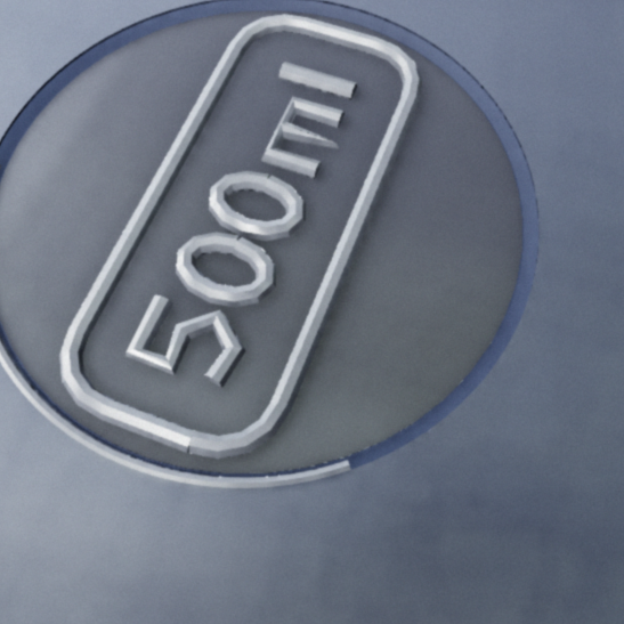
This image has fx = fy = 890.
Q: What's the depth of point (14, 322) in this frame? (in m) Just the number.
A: 0.065
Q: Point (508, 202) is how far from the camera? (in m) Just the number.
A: 0.068
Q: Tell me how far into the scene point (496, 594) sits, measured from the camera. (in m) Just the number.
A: 0.056
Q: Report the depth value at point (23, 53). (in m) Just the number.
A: 0.074
